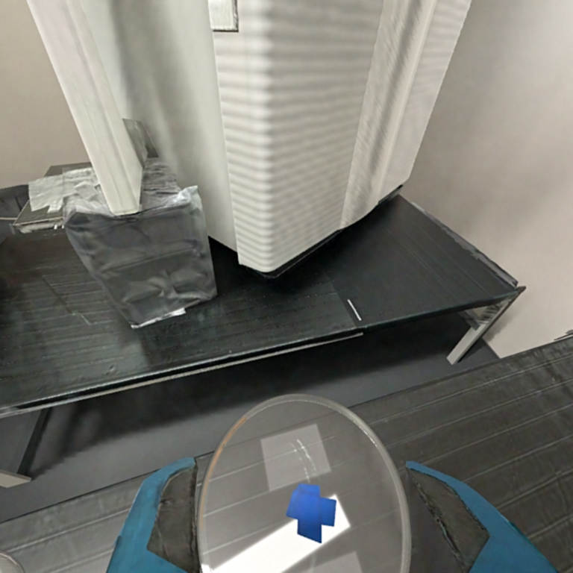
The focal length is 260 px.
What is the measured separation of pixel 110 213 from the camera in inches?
7.32

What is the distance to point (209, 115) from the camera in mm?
193

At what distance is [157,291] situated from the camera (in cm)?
23.6

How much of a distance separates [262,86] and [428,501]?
0.202 metres

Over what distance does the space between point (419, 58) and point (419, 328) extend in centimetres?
36.1

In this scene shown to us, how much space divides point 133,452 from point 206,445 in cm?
8.3

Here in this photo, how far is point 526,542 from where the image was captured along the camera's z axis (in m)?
0.070

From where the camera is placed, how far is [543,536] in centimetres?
14.7

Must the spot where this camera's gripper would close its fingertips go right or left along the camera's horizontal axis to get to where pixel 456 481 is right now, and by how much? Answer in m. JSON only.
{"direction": "right", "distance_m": 0.059}

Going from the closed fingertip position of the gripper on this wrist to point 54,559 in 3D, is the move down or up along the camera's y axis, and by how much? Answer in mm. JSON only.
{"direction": "down", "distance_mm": 50}

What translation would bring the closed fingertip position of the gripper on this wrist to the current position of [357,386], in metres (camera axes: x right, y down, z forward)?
(0.092, 0.048, 0.246)

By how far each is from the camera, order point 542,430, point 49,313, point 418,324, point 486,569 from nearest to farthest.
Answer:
point 486,569, point 542,430, point 49,313, point 418,324

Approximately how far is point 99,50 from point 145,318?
0.258m

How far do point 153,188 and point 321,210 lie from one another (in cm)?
14.7

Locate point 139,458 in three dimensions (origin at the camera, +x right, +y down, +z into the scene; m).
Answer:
(-0.171, 0.199, 0.305)

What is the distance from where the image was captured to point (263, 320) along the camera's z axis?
259 mm

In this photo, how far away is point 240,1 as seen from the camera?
0.128 metres

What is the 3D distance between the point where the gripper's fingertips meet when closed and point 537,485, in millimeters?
157

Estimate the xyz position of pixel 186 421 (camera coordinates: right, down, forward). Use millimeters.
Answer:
(-127, 172, 334)

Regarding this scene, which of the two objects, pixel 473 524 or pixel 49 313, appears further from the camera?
pixel 49 313

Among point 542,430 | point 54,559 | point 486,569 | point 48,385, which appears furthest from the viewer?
point 48,385

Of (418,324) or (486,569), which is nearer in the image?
(486,569)

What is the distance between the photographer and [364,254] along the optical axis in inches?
13.40

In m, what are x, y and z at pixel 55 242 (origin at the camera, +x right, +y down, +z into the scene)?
(-0.304, -0.057, 0.346)

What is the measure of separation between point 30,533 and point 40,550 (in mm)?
12

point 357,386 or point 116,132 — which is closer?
point 116,132

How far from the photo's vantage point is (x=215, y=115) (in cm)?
18.9
